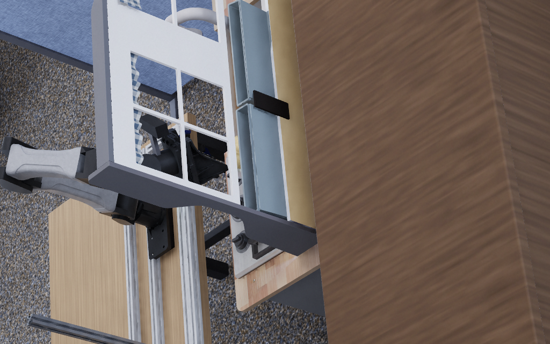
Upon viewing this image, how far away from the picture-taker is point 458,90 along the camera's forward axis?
3.067 m

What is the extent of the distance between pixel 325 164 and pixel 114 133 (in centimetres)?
40.0

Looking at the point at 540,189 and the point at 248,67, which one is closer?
the point at 540,189

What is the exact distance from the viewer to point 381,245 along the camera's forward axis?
10.212 feet

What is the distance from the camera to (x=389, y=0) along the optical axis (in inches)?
129.37

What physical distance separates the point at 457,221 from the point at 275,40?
810mm

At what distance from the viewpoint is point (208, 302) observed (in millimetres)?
3754

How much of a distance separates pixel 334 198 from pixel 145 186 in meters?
0.348

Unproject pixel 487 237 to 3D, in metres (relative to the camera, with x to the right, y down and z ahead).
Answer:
(0.351, 0.109, 2.912)

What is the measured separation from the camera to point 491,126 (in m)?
2.979

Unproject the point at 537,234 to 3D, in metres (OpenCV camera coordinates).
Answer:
(0.435, 0.103, 2.918)

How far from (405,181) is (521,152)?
22.7 centimetres

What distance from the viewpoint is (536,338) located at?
2.769 meters

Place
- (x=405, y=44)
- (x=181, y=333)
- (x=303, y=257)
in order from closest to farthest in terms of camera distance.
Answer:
(x=405, y=44) → (x=303, y=257) → (x=181, y=333)

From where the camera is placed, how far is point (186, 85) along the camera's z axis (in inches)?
196.48

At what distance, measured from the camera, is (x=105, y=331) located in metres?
3.988

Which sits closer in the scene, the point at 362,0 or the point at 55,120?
the point at 362,0

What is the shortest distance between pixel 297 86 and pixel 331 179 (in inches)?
15.84

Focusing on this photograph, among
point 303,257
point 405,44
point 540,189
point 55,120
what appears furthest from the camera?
point 55,120

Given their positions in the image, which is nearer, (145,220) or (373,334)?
(373,334)

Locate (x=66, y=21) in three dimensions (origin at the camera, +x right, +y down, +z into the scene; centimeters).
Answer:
(-54.6, -39.4, 462.9)

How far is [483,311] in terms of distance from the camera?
2.873m

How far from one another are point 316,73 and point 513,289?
744 mm
